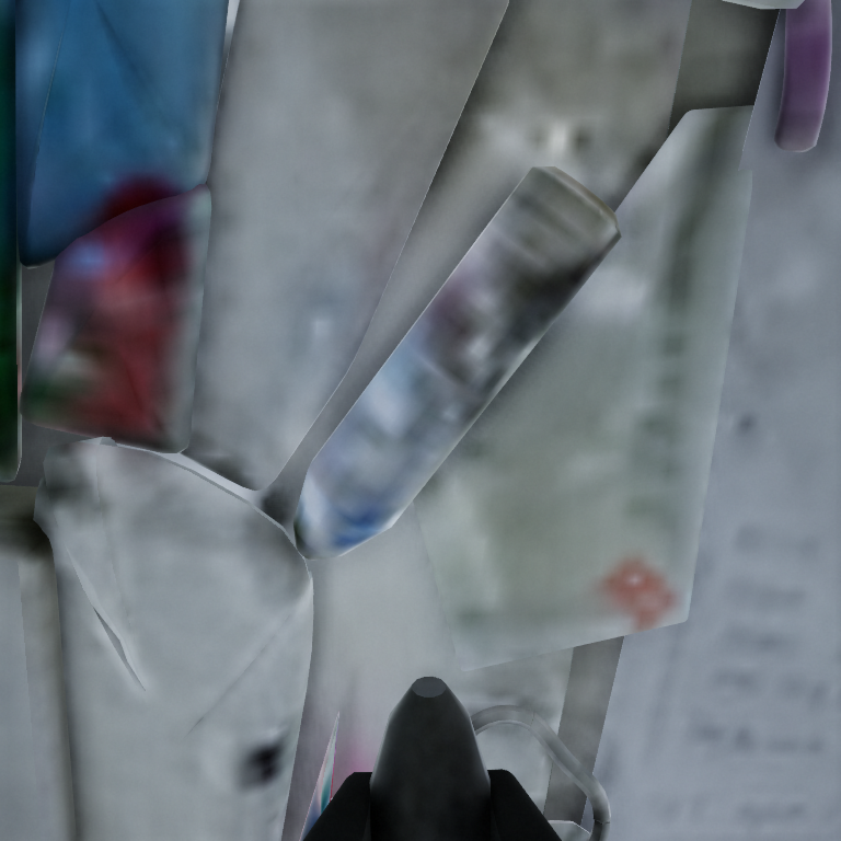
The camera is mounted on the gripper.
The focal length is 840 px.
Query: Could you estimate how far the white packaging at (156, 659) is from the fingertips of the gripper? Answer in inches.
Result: 2.2
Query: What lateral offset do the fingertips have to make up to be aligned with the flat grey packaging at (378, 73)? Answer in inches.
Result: 0.3 to the left
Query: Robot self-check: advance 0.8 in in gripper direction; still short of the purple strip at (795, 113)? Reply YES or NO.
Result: YES.
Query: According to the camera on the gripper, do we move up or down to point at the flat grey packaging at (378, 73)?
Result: up
